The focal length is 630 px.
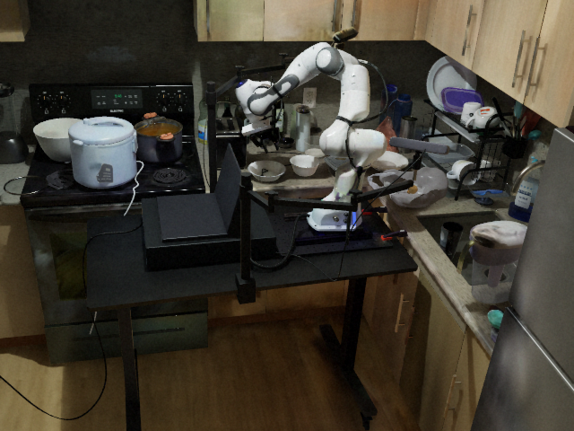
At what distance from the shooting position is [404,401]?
2931 millimetres

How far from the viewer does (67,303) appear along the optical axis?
287.0 cm

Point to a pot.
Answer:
[150,148]

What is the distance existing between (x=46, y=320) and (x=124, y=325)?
57.9cm

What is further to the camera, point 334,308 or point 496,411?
point 334,308

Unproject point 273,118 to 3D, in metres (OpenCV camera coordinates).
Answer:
(-0.068, -0.512, 3.318)

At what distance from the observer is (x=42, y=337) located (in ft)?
10.312

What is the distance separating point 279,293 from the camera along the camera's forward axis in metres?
3.228

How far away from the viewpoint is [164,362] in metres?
3.087

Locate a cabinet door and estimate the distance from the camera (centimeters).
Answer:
[424, 349], 254.8 centimeters

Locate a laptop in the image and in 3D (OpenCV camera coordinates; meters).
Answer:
(180, 210), at (-0.413, -0.019, 2.452)

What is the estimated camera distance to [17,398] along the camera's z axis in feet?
9.335

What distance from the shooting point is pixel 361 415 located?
2777 millimetres

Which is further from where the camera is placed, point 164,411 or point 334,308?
point 334,308

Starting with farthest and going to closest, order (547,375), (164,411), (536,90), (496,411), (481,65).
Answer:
(164,411)
(481,65)
(536,90)
(496,411)
(547,375)

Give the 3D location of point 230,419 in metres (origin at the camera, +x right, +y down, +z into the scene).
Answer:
(-0.252, 0.904, 2.792)

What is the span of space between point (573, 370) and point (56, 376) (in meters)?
2.372

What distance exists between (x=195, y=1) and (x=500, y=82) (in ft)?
4.633

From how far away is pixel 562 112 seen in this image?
80.54 inches

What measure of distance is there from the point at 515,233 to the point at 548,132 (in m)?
0.730

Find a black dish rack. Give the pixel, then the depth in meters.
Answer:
[512,147], 2.712 meters
